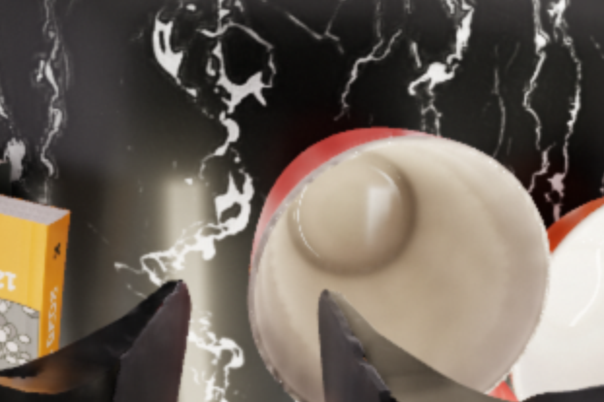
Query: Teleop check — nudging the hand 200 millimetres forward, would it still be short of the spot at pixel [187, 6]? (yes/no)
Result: No.
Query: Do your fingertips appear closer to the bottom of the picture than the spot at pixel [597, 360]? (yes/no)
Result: No.
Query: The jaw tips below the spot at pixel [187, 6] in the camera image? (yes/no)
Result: Yes.
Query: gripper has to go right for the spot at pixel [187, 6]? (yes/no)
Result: No.
